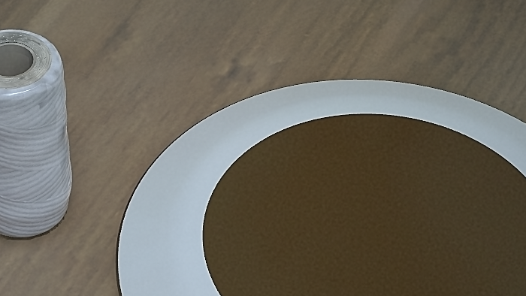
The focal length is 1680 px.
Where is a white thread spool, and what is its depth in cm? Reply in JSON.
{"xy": [22, 104], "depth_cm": 77.3}
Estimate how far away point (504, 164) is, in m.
0.856
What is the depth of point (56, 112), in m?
0.791
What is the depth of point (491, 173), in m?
0.851
